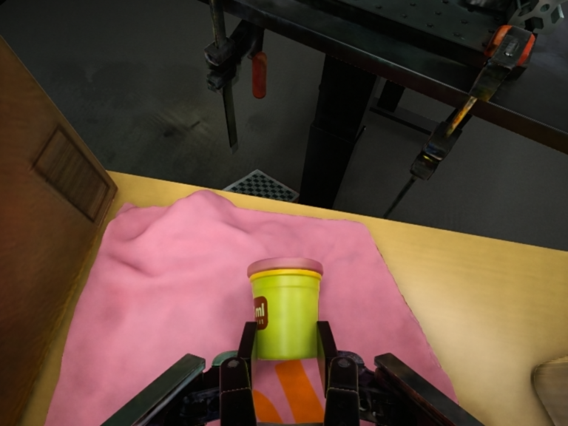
Measured in 3D, the distance from the surface at 199,151 to the surface at 544,169 is 59 inches.
Measured from the camera, the surface at 361,314 is 9 inches away.
From the viewpoint of this photo, the surface at 542,271 is 10 inches away.
From the surface at 51,424 to the surface at 195,21 it is 78 inches.
The estimated distance from the surface at 78,149 to the surface at 542,271 is 16 inches.
In this image, the depth of the surface at 78,149 is roughly 9 inches.
Of the surface at 199,151 and the surface at 51,424, the one with the larger depth is the surface at 199,151.
In camera coordinates, the surface at 195,21 has a depth of 67 inches.
